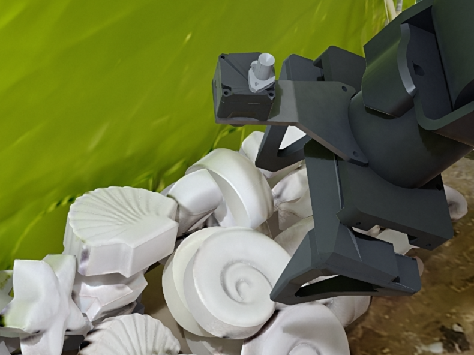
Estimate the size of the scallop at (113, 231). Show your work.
Physical size ≈ 6.8 cm
Edge pixels: (65, 229), (176, 234)
Size in pixels = √((176 − 65)² + (234 − 229)²) = 111 px
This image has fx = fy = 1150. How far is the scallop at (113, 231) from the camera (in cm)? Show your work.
Depth = focal length × physical size ÷ size in pixels = 1150 × 6.8 ÷ 111 = 70.5 cm
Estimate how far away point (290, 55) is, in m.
0.62
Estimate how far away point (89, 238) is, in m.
0.67
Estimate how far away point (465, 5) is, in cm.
51.7
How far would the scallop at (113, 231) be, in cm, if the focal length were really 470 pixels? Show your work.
Depth = focal length × physical size ÷ size in pixels = 470 × 6.8 ÷ 111 = 28.8 cm
